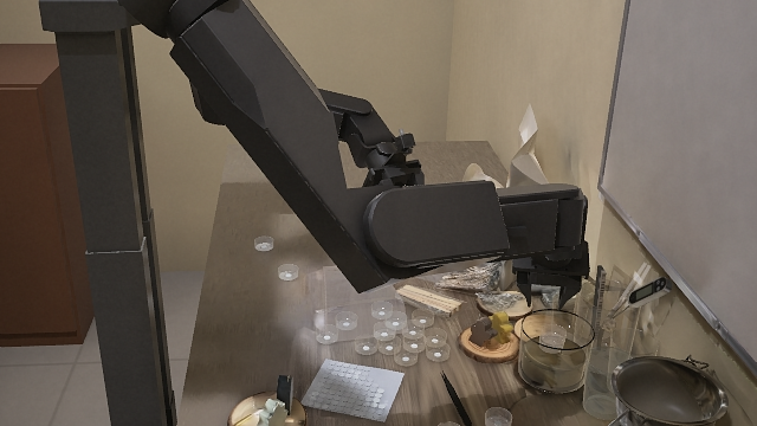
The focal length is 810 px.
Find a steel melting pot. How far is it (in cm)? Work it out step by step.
Position in the image: (662, 391)
Opposite edges: (612, 389), (725, 389)
Span in pixels = 725 - 612 = 113 px
Actual span ≈ 13.6 cm
Depth = focal length · actual span / span in pixels = 810 · 13.6 / 113 = 97.5 cm
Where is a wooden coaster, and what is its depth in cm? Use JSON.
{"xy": [473, 353], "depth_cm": 126.0}
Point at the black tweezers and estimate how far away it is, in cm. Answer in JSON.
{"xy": [460, 406], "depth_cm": 114.8}
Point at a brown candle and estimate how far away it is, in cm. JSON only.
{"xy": [480, 327], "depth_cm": 125.8}
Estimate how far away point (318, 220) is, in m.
0.835
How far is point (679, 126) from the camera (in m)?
1.084
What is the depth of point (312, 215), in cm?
83.7
